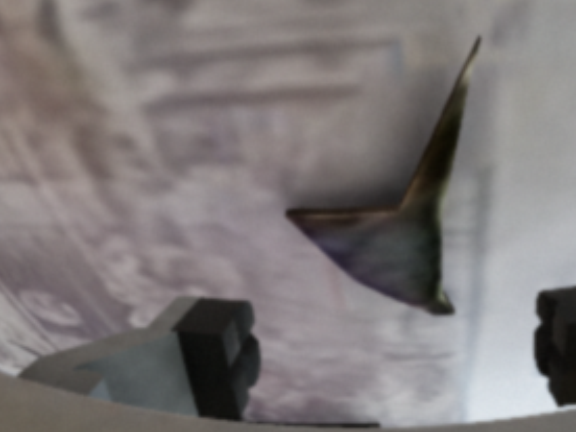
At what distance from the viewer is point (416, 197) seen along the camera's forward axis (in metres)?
0.091

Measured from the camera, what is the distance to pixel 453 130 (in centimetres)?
7.9

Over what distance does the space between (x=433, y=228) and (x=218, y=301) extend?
47mm

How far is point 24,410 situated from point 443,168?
7.8 centimetres

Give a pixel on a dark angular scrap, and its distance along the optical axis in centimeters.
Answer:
(393,243), 10.3 centimeters

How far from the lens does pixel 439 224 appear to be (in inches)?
3.84

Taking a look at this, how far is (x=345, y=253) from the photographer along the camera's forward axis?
109mm

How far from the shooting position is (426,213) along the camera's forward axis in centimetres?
9.5

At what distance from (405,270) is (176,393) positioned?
0.200 feet

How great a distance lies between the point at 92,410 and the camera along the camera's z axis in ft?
0.143

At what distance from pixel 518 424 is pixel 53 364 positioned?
0.204ft

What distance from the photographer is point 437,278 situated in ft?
0.369

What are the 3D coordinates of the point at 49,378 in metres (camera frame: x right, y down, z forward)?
(-0.035, 0.024, 0.061)

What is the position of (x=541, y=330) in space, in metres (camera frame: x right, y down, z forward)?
(0.047, 0.024, 0.081)

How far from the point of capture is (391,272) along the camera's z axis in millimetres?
113
